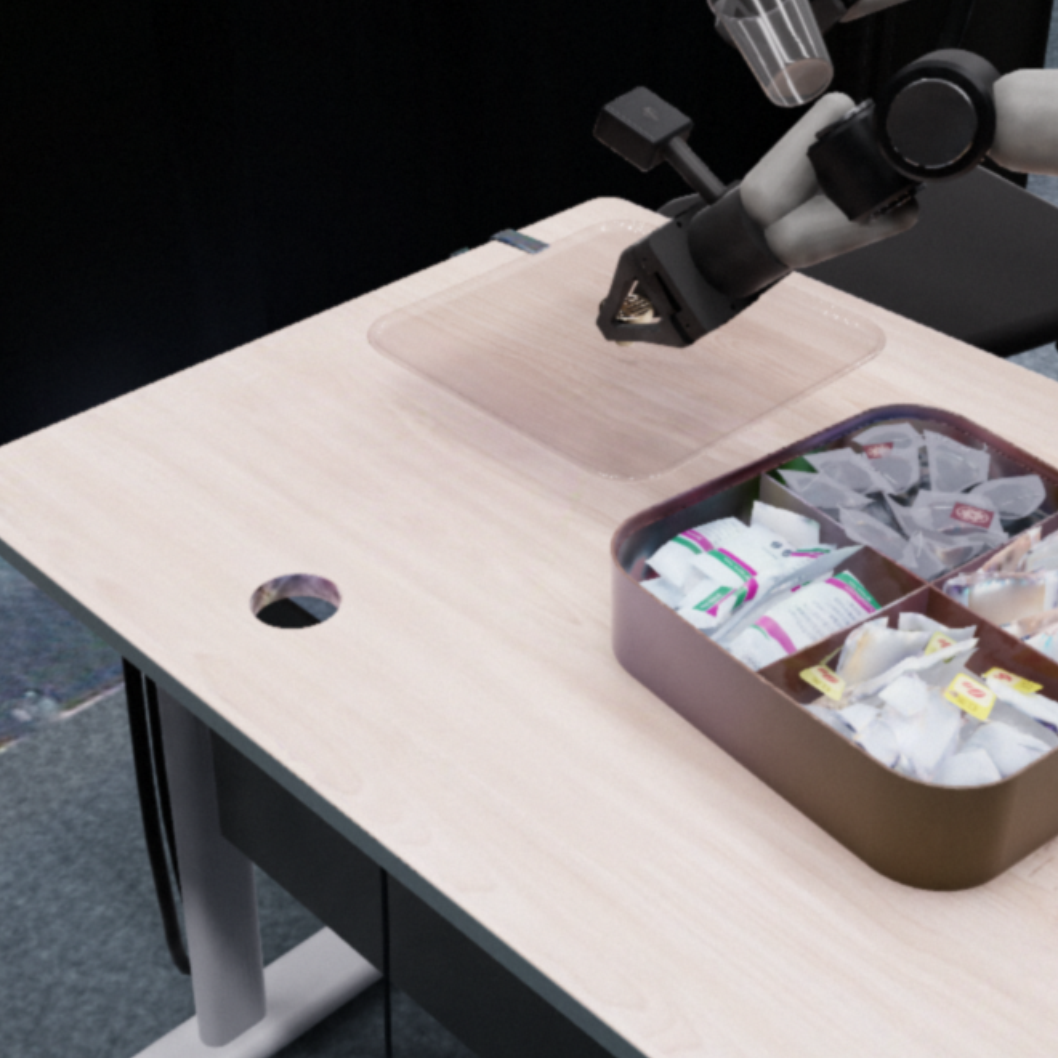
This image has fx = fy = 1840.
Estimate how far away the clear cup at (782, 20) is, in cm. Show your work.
Physical span ≈ 5.6 cm
Edge pixels: (737, 48), (810, 4)
Span in pixels = √((810 - 737)² + (48 - 4)²) = 85 px
Depth = focal length × physical span / span in pixels = 1840 × 5.6 / 85 = 121.2 cm
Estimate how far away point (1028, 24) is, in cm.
286.8
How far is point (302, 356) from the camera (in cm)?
124.2
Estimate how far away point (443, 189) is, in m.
2.650
